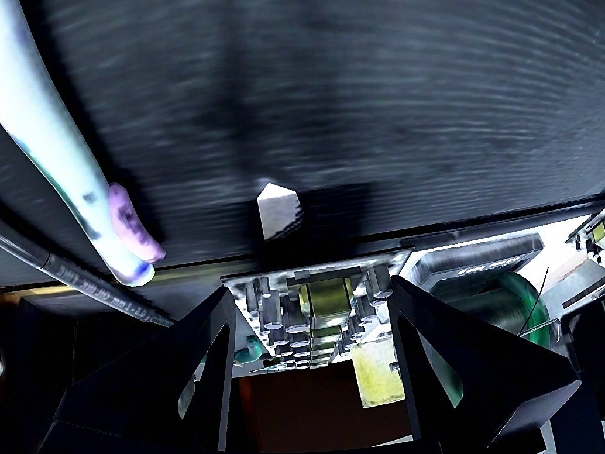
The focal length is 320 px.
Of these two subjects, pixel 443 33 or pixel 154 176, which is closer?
pixel 443 33

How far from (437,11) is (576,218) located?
21.5cm

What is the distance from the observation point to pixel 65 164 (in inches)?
2.52

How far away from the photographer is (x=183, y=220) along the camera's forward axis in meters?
0.114

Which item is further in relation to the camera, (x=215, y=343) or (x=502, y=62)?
(x=215, y=343)

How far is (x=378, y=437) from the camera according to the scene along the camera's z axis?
2.811 feet

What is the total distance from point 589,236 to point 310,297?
251 millimetres

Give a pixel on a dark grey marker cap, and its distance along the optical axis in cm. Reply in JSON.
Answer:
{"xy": [12, 242], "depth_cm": 8.3}

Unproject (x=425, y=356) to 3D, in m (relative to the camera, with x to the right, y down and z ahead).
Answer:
(0.043, 0.045, 0.098)

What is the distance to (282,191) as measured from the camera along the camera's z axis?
0.365ft

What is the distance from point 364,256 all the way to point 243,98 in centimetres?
6.5

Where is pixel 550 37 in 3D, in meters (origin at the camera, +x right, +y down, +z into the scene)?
(0.080, -0.061, 0.067)

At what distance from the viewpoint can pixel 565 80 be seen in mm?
82

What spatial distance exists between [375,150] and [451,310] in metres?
0.056

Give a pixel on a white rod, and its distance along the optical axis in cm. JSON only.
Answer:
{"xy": [19, 107], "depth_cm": 4.6}

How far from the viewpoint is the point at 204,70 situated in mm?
67

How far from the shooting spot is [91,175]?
2.85 inches

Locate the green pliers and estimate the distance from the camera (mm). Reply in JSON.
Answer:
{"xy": [249, 356], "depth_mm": 289}

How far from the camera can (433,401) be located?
3.47 inches

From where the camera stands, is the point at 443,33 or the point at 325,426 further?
the point at 325,426

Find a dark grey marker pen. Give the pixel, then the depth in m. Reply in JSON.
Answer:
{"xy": [63, 273], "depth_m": 0.107}
